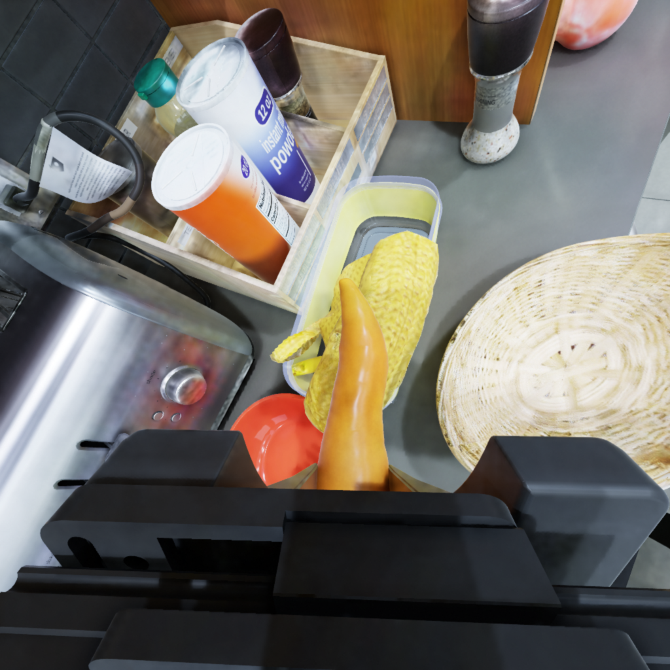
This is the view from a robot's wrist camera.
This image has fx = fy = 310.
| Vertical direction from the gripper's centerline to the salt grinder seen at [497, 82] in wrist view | up |
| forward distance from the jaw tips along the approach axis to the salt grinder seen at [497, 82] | 9.8 inches |
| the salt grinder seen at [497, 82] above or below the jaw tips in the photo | above |
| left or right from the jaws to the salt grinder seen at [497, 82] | right |
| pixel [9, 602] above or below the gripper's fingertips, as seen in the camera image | below |
